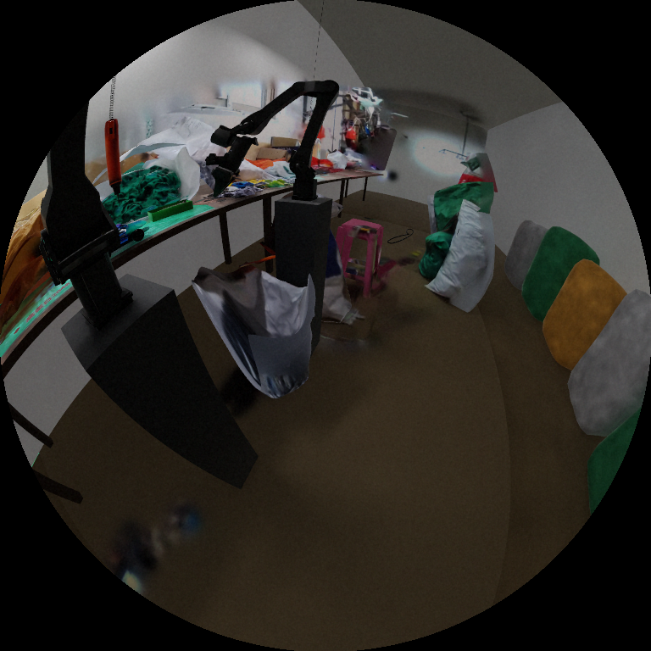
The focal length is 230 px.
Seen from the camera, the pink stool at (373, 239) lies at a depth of 118.3 centimetres.
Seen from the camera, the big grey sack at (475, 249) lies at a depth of 122.1 centimetres.
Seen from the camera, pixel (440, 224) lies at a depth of 164.5 centimetres.
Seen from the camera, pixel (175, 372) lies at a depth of 25.5 centimetres.
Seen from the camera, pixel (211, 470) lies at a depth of 38.1 centimetres.
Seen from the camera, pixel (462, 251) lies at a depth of 127.0 centimetres.
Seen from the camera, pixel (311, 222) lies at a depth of 60.8 centimetres.
